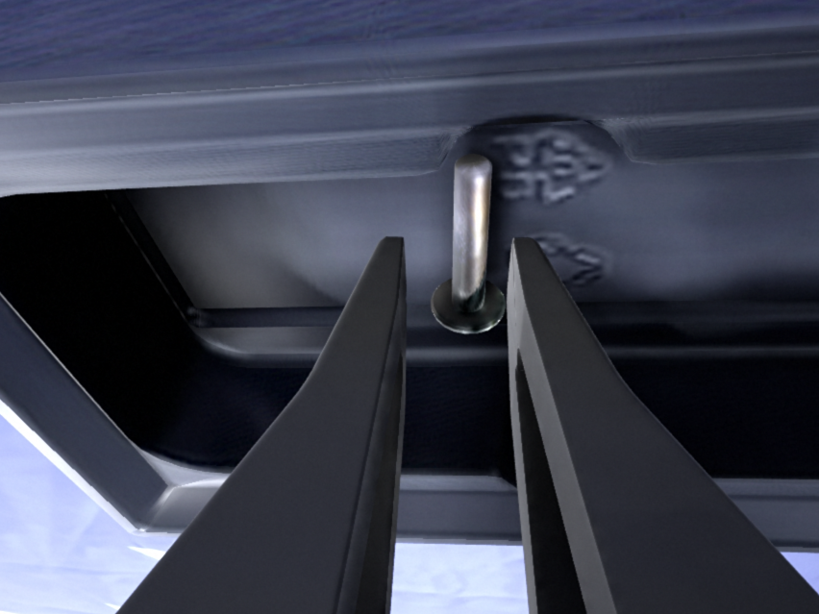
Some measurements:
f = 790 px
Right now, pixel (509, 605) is 206 mm from the gripper tips.
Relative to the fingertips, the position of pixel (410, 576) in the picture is lower.
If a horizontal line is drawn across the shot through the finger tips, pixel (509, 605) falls below it.
